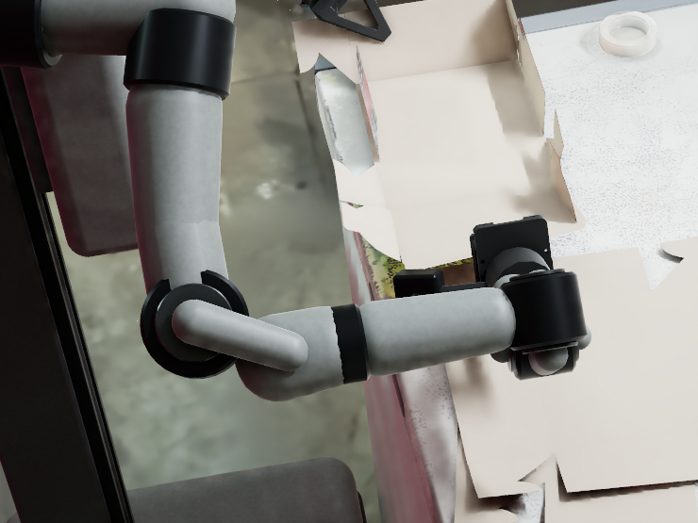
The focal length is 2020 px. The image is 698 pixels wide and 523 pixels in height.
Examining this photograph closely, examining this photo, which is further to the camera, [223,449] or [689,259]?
[223,449]

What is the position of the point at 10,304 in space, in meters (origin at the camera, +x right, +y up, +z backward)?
(-0.343, -0.044, -2.046)

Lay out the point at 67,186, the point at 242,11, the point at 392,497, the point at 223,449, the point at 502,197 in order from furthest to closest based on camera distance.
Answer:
the point at 242,11, the point at 223,449, the point at 392,497, the point at 502,197, the point at 67,186

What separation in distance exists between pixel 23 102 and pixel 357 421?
1236 mm

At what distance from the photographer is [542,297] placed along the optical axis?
5.340 ft

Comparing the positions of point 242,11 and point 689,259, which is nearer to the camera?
point 689,259

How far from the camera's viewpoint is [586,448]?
1.814 m

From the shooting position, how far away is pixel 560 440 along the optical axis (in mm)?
1823

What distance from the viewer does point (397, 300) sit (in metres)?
1.645

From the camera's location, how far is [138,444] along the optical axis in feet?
9.842

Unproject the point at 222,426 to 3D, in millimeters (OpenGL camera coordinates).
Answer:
(-189, -246, -3010)

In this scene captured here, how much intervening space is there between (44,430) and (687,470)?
74.3 centimetres

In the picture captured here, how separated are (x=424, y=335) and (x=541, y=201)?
1.388 ft

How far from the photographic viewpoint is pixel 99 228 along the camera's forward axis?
1947mm

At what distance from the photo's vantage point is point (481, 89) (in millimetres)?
2177

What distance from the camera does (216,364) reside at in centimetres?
161.4

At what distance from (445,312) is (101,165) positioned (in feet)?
1.401
